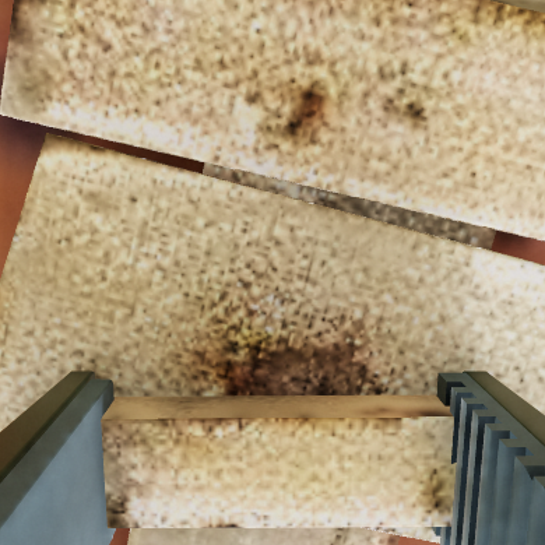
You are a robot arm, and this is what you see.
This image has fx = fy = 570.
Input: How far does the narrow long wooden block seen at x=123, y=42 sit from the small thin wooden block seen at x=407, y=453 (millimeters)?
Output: Roughly 67 mm.
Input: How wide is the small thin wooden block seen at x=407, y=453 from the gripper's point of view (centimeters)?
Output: About 1.8 cm, judging by the image.
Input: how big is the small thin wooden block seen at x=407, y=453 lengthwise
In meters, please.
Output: I'd put the small thin wooden block seen at x=407, y=453 at 0.047 m.
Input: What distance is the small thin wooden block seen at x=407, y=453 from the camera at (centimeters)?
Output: Close to 7.7 cm.
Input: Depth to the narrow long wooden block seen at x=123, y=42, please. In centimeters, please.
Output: 7.6 cm.
